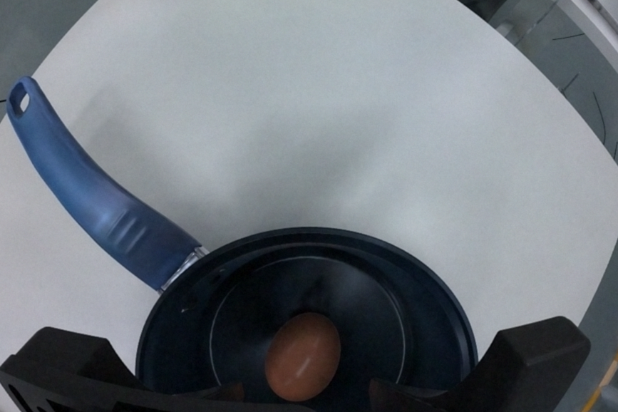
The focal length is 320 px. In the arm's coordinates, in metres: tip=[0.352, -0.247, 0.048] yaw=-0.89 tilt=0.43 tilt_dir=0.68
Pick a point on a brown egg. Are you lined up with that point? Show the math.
Brown egg: at (291, 374)
Spot straight below the gripper: (306, 373)
Error right in the image ≈ -0.008 m
Error up in the image ≈ -0.001 m
Image right, in the arm's axes = (cos(yaw), sin(yaw)) = (cos(-0.89), sin(-0.89)) = (0.629, -0.777)
Image up, in the arm's axes = (-sin(yaw), cos(yaw)) = (0.777, 0.629)
Move = error right · image right + error up · image up = -0.008 · (0.629, -0.777) + (-0.001) · (0.777, 0.629) = (-0.006, 0.006) m
Target = tip + move = (0.352, -0.247) + (-0.006, 0.006) = (0.346, -0.241) m
Distance to move = √((-0.006)² + 0.006²) = 0.008 m
Lined up (within 0.02 m)? 0.008 < 0.02, so yes
